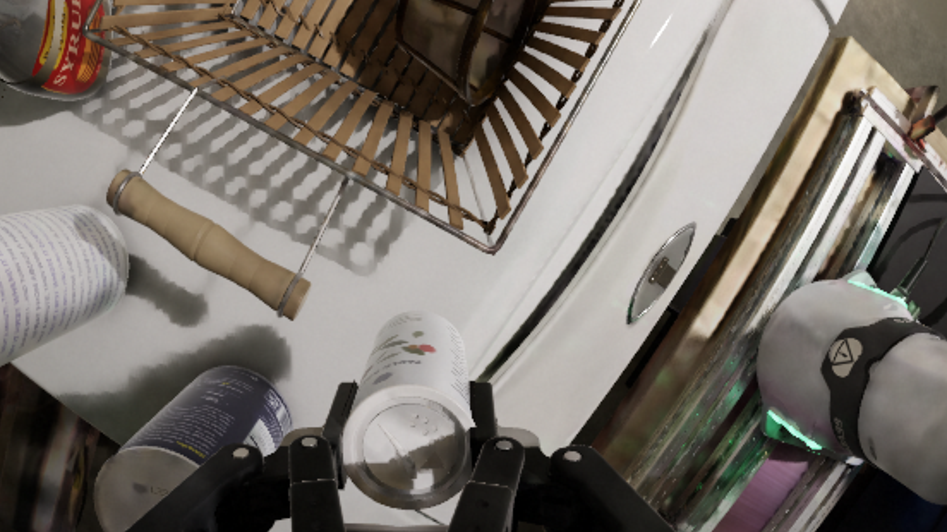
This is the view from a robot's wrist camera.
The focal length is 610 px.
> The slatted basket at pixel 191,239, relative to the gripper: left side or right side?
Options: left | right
left
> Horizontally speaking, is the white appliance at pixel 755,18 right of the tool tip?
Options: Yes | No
Yes
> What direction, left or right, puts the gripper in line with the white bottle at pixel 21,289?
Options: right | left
left
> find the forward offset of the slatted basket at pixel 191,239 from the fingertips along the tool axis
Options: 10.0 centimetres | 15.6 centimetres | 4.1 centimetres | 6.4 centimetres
6.4 centimetres
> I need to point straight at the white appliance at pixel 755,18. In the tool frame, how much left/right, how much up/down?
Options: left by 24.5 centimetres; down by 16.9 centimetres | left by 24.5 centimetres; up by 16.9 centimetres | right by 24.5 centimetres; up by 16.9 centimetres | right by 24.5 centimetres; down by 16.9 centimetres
right by 24.5 centimetres; up by 16.9 centimetres
